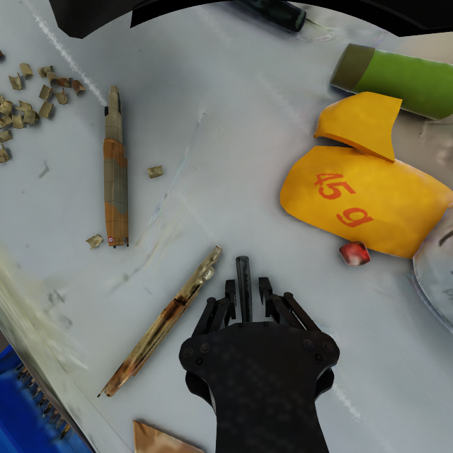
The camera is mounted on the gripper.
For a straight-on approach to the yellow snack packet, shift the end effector 0.107 m to the right and 0.080 m up.
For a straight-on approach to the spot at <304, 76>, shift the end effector 0.059 m to the right and 0.192 m up.
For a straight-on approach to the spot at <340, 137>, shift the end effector 0.082 m to the right and 0.130 m up.
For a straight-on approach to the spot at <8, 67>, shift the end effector 0.275 m to the left and 0.210 m up.
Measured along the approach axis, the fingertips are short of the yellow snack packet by 0.010 m.
